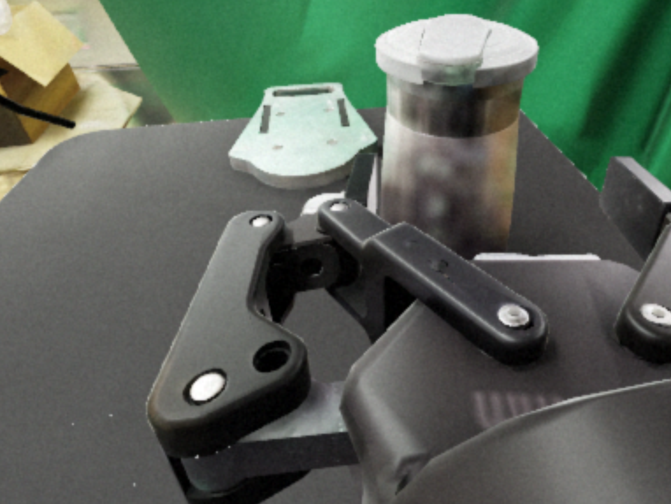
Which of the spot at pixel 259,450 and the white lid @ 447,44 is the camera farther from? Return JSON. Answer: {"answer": "white lid @ 447,44"}
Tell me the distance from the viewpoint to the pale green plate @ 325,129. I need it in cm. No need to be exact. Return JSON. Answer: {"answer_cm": 58}
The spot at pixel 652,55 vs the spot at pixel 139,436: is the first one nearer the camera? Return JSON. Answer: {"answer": false}
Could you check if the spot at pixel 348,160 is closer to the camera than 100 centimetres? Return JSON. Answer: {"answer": true}
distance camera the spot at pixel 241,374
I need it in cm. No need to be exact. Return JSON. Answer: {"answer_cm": 8}
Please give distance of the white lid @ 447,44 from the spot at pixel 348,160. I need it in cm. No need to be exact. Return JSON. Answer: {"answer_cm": 34}
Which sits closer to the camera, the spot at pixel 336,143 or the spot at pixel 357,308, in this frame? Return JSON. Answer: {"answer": "spot at pixel 357,308"}
